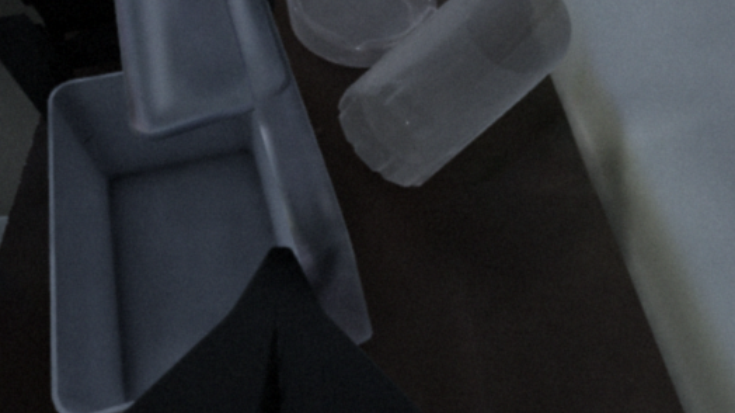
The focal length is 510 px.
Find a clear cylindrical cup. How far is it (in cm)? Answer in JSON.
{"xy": [421, 118], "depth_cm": 23.3}
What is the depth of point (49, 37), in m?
0.25
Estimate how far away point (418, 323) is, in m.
0.24
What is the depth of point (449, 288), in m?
0.25
